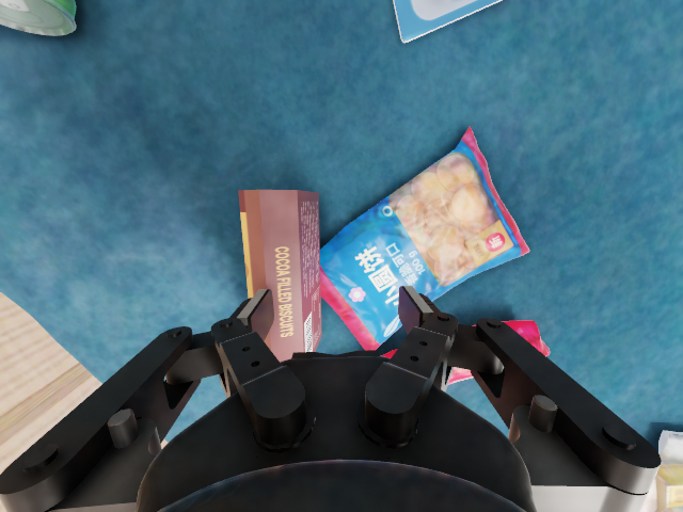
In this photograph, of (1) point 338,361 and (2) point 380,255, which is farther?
(2) point 380,255

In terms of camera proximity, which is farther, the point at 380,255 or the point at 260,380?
the point at 380,255

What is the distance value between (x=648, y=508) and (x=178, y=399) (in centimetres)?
49.9

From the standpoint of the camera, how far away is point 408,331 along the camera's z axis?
5.23 inches

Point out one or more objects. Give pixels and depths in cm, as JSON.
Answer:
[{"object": "blue biscuit bag", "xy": [403, 248], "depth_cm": 20.8}]

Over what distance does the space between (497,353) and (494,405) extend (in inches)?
0.80

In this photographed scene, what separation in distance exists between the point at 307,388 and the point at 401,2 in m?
0.251

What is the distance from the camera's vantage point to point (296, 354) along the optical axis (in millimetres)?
87

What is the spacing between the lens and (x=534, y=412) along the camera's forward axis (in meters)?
0.065

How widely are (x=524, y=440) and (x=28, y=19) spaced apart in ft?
1.107

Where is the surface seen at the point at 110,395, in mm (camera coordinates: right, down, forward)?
(-65, 39, 69)

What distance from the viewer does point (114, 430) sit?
0.060 m

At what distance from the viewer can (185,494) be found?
46 millimetres

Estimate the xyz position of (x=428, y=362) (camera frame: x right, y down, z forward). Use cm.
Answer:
(2.6, 3.1, 7.2)

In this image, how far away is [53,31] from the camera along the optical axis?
0.564 feet

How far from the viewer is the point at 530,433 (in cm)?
6.3

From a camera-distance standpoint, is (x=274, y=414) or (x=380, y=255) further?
(x=380, y=255)

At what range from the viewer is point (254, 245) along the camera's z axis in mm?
152
